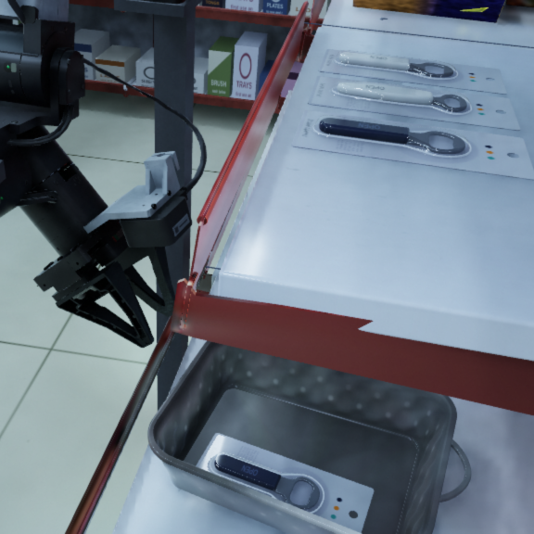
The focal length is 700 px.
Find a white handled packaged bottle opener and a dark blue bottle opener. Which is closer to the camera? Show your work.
White handled packaged bottle opener: at (466, 114), depth ~ 54.5 cm
Dark blue bottle opener: at (464, 146), depth ~ 47.9 cm
Comparison: 47.9 < 54.5
Closer: dark blue bottle opener
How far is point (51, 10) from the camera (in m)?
0.505
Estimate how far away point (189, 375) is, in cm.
68.3
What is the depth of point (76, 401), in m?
1.749
